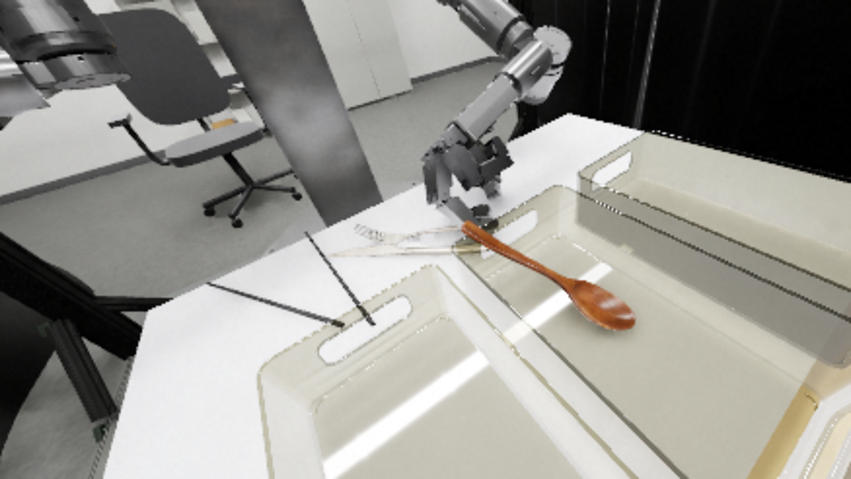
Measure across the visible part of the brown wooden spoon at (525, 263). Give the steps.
Actual span: about 18.3 cm
Edges: (461, 227), (632, 325)
Span in the image = sqrt((632 - 461)^2 + (325 - 227)^2) = 197 px
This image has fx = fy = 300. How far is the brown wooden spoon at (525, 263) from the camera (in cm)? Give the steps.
Depth = focal length * actual span / span in the image = 300 * 18.3 / 197 = 27.9 cm
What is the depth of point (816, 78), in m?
0.94
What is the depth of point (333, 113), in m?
0.57
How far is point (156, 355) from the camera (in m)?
0.33
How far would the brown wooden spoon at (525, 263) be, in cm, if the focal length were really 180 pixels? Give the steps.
Depth = focal length * actual span / span in the image = 180 * 18.3 / 197 = 16.7 cm
